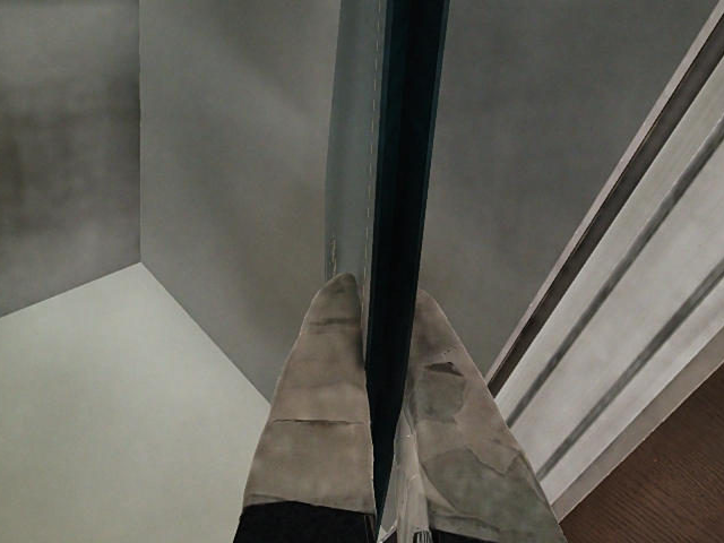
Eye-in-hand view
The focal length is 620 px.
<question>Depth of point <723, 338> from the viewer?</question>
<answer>35 cm</answer>
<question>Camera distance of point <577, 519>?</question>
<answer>56 cm</answer>
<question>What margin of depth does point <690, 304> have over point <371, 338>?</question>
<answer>26 cm</answer>
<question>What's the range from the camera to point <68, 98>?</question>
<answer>60 cm</answer>
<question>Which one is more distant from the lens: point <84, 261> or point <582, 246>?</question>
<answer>Point <84, 261></answer>
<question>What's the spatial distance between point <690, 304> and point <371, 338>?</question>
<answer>32 cm</answer>
